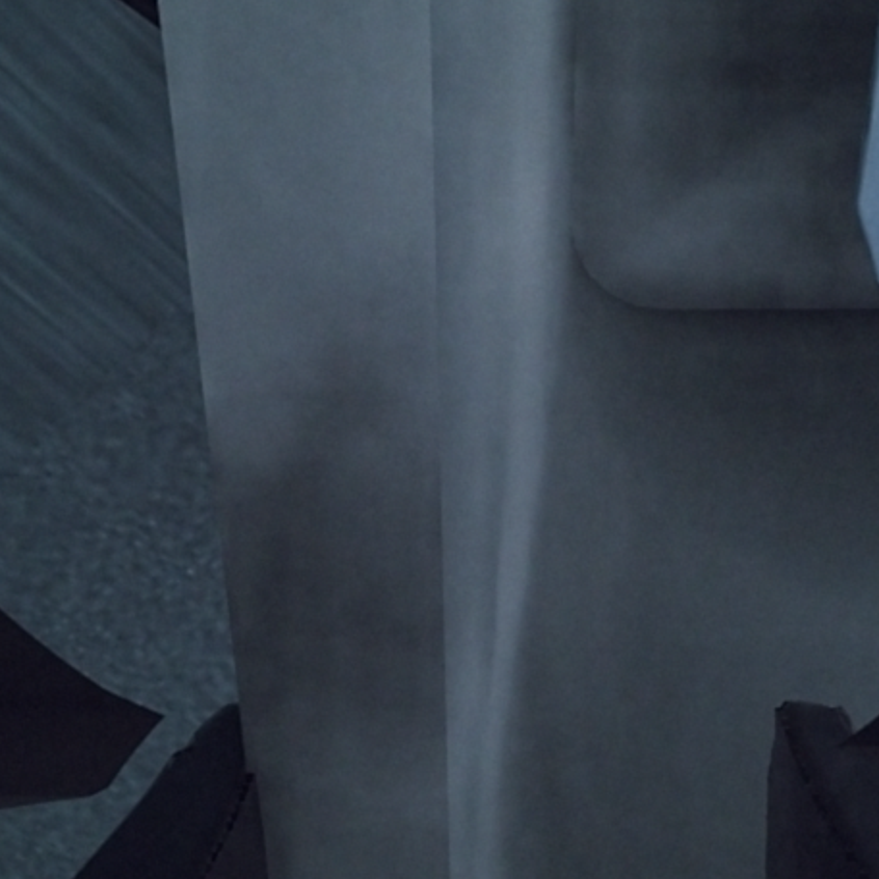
> Do I correct left or right to get aligned with the surface at (725, 548)? Tell me briefly.
Confirmed: right.
> Does the extended centerline of the gripper come within 2 cm of the surface at (710, 816)? Write 1 for yes and 0 for no.
0
> How far forward until the jaws are level with the surface at (725, 548)? Tell me briefly.
That'd be 8.7 cm.
> how far do the fingers have to go forward to get to the surface at (710, 816)
Tell me briefly.
3.7 cm in the pointing direction.
